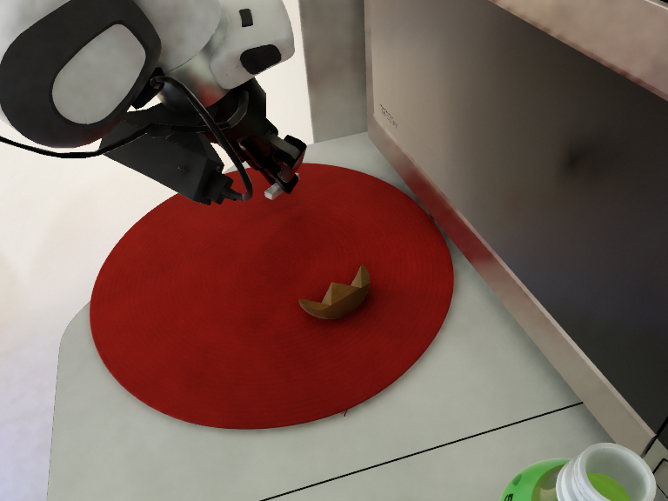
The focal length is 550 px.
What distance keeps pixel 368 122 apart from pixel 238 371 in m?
0.354

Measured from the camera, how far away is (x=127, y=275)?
579 millimetres

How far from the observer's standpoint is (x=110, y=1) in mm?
337

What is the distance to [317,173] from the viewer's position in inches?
27.11

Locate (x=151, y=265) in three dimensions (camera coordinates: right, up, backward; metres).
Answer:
(-0.196, -0.017, -0.587)

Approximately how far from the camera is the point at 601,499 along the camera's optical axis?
19.6 centimetres

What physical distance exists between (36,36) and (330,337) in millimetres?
325

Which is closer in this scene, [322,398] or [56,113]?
[56,113]

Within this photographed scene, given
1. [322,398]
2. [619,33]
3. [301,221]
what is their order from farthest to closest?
1. [301,221]
2. [322,398]
3. [619,33]

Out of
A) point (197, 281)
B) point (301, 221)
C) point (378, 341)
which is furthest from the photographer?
point (301, 221)

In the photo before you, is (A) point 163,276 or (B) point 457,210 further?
(A) point 163,276

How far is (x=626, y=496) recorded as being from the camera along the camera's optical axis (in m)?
0.256

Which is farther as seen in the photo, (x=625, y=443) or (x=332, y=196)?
(x=332, y=196)

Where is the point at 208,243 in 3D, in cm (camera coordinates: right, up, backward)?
(-13.9, 0.7, -60.6)

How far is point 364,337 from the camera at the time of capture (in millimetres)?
501

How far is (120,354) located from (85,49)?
282mm

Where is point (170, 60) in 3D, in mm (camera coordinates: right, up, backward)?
(-121, 141, -404)

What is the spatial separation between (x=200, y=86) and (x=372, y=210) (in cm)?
26.2

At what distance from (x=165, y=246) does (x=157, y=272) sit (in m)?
0.041

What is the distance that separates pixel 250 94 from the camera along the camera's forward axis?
18.85 inches

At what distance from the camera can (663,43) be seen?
0.870ft

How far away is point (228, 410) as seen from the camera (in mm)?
454

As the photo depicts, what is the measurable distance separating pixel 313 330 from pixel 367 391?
0.081 m
